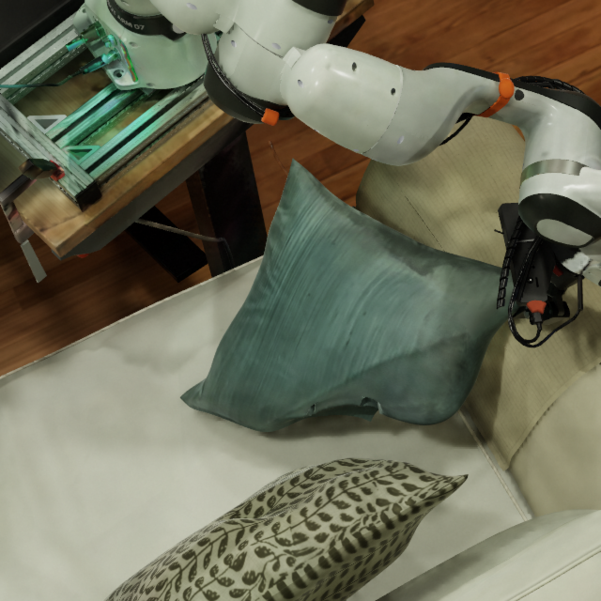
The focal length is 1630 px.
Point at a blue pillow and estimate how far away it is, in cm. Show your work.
Position in the image: (321, 326)
Edges: (250, 287), (471, 391)
Span in the image = √((471 - 250)² + (391 - 287)²) = 244 px
Real span ≈ 33.8 cm
Depth = focal length × real span / span in the image = 1630 × 33.8 / 244 = 225.8 cm
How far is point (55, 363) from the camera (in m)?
2.452
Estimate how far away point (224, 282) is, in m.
2.501
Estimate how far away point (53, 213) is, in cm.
228.4
